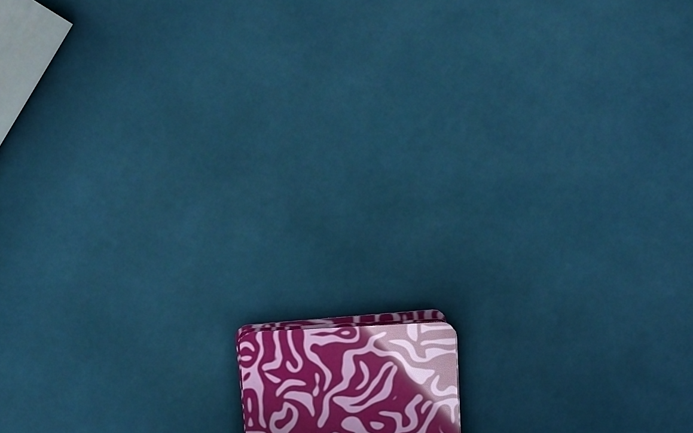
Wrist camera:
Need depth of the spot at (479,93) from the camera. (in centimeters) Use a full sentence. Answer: Relative to the camera, the spot at (479,93) sits at a depth of 20.9 cm.
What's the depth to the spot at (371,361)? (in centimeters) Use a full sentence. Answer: Relative to the camera, the spot at (371,361) sits at a depth of 20.7 cm.
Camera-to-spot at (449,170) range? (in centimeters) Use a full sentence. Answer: The estimated depth of the spot at (449,170) from the camera is 21.1 cm.
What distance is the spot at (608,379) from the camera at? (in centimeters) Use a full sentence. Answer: Looking through the camera, the spot at (608,379) is about 21.5 cm away.
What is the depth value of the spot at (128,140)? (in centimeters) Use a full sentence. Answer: The camera sees the spot at (128,140) at a depth of 21.0 cm.
